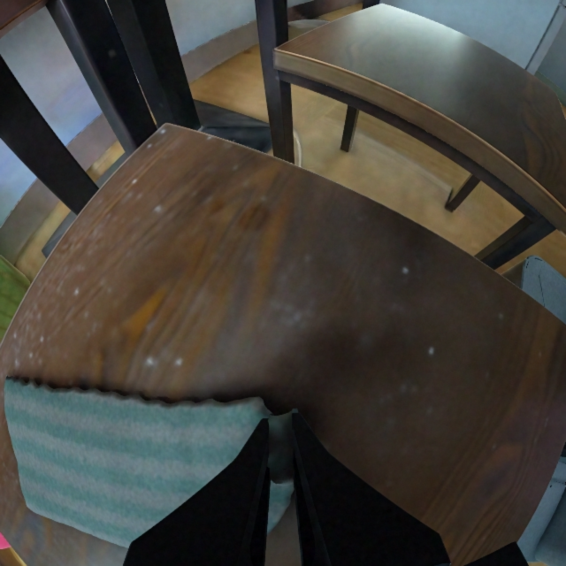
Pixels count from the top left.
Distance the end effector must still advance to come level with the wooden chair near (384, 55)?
0.203 m or so.
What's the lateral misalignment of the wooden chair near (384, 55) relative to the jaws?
0.115 m right to line up with the wooden chair near (384, 55).
